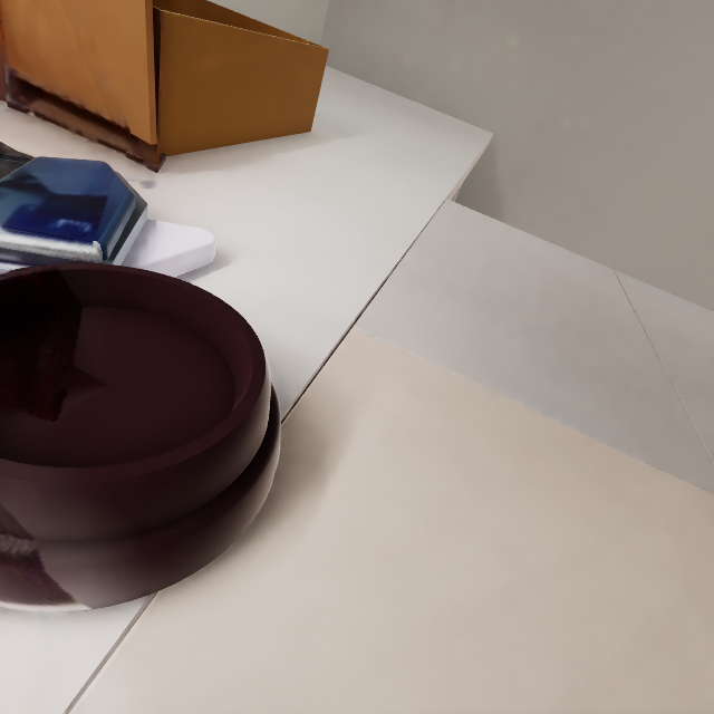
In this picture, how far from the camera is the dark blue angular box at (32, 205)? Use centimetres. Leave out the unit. 13.9
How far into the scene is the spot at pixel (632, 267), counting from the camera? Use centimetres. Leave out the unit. 113.7
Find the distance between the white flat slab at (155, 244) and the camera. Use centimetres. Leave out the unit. 16.7
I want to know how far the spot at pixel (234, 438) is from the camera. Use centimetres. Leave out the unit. 8.7
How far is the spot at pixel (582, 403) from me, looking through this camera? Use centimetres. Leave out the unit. 19.5
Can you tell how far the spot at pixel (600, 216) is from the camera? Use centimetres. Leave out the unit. 110.3
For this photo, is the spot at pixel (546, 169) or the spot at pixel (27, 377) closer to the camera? spot at pixel (27, 377)
